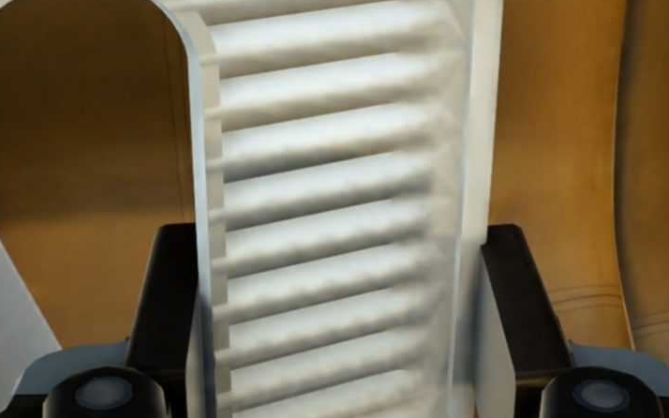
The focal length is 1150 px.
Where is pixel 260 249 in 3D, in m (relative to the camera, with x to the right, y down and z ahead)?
(-0.009, 0.005, 0.135)

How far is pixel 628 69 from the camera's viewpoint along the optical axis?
56.1 centimetres

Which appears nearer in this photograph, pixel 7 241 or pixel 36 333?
pixel 36 333

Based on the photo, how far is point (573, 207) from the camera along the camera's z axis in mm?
564

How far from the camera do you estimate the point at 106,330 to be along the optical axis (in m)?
0.552

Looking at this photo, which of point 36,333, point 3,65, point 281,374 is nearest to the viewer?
point 281,374

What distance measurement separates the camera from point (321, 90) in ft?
0.425

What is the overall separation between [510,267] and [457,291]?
0.033 ft

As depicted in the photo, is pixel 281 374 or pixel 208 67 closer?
pixel 208 67

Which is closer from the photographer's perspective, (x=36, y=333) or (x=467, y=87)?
(x=467, y=87)

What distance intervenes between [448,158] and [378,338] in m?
0.026

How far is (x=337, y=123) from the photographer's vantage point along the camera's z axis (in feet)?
0.437

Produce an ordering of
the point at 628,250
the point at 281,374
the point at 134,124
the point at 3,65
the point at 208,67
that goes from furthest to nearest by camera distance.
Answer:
1. the point at 628,250
2. the point at 134,124
3. the point at 3,65
4. the point at 281,374
5. the point at 208,67

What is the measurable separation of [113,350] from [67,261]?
17.05 inches

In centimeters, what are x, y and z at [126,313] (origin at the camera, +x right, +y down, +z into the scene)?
(-10.0, 5.0, 55.5)

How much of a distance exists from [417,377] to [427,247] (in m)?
0.019

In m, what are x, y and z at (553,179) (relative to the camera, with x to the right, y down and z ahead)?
(0.107, -0.014, 0.562)

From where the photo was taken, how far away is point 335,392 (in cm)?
15.0

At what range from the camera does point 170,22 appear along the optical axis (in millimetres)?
526

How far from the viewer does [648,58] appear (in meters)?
0.557

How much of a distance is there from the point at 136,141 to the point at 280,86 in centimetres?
43.4

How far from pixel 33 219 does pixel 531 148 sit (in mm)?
242

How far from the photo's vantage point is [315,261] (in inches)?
5.54
